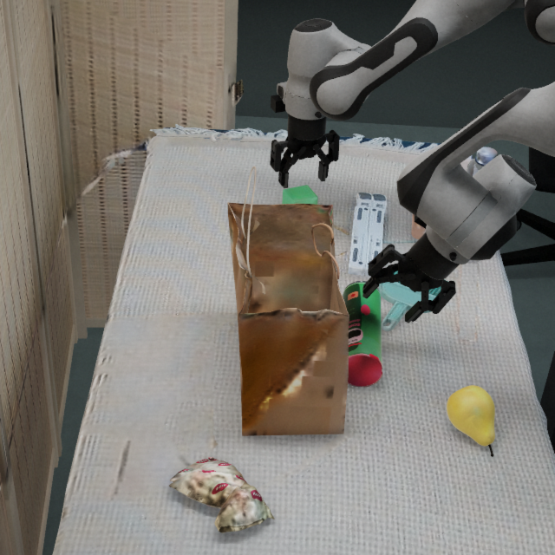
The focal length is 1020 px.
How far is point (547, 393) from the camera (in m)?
2.261
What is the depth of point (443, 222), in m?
1.467
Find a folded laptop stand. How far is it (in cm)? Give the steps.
Location: (375, 225)
Edges: (352, 232), (382, 235)
Apparent size = √((382 - 352)² + (235 - 232)²) = 30 px
True size ≈ 6.1 cm
Depth = focal length · true size / apparent size = 1020 · 6.1 / 30 = 207.4 cm
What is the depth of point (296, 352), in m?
1.491
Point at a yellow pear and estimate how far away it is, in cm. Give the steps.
Location: (467, 404)
Edges: (465, 433), (492, 400)
Apparent size = √((492 - 465)² + (433 - 400)²) = 43 px
True size ≈ 6.7 cm
Depth = focal length · true size / apparent size = 1020 · 6.7 / 43 = 158.9 cm
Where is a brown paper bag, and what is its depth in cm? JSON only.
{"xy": [278, 332], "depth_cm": 146.5}
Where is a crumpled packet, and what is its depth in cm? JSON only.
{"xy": [209, 473], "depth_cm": 146.8}
